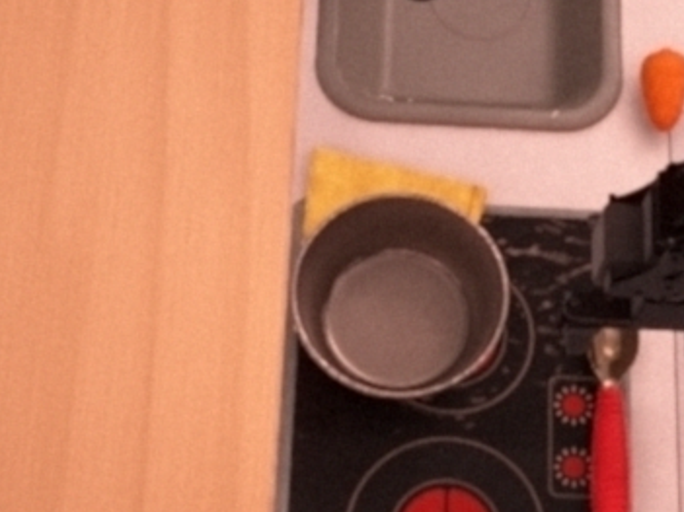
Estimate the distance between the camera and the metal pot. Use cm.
Approximately 79.9 cm.
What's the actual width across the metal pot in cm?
Approximately 11.8 cm.
